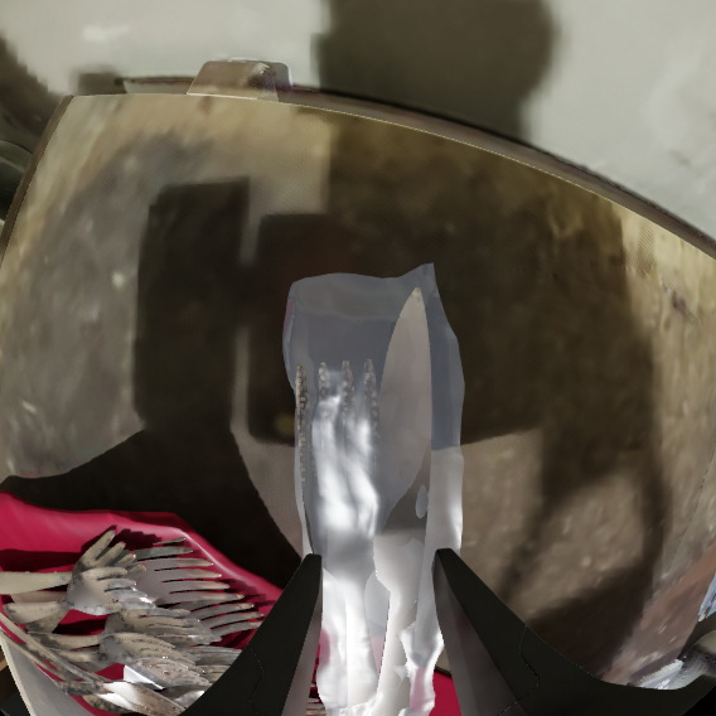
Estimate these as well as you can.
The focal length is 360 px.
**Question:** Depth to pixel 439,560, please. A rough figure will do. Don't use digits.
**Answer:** nine centimetres

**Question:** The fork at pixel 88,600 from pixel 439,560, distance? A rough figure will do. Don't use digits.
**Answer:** fifteen centimetres

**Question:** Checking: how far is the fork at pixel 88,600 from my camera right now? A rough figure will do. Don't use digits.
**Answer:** ten centimetres

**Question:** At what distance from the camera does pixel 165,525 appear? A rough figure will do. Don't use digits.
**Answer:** nine centimetres

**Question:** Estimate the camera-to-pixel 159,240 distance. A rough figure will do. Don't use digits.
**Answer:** twelve centimetres

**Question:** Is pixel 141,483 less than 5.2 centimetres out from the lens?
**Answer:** no

